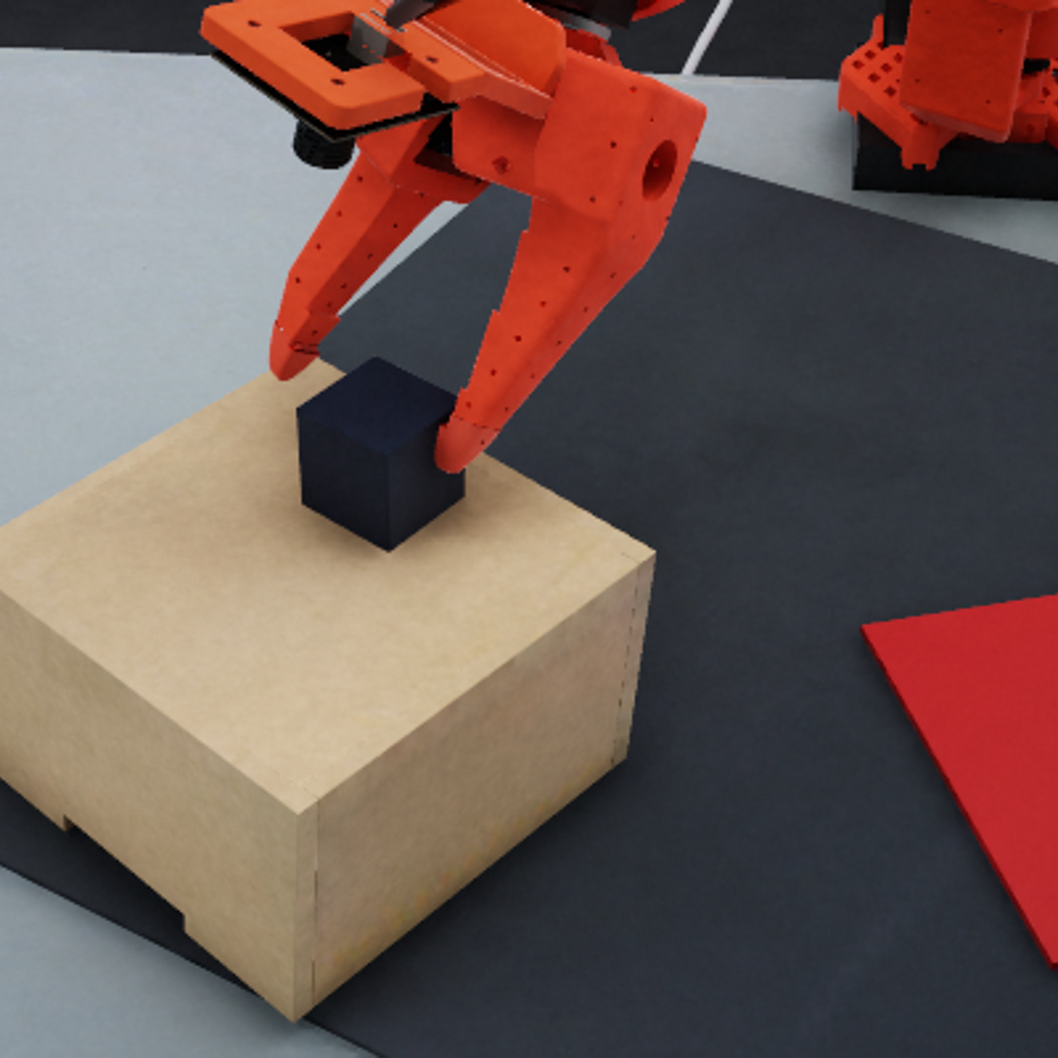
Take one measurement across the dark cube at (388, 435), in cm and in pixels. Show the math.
True span ≈ 4.1 cm
Edges: (344, 526), (419, 375)
Span in the image = √((419 − 344)² + (526 − 375)²) = 169 px
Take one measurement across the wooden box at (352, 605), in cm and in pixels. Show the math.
True span ≈ 13.9 cm
Edges: (78, 825), (518, 473)
Span in the image = √((518 − 78)² + (825 − 473)²) = 563 px
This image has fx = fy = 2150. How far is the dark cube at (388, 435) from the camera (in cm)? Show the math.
Depth = focal length × true span ÷ span in the image = 2150 × 4.1 ÷ 169 = 52.2 cm
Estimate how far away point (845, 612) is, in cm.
59.5
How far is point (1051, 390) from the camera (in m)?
0.669
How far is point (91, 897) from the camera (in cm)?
52.9
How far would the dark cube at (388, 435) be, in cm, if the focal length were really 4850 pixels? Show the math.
Depth = focal length × true span ÷ span in the image = 4850 × 4.1 ÷ 169 = 117.7 cm
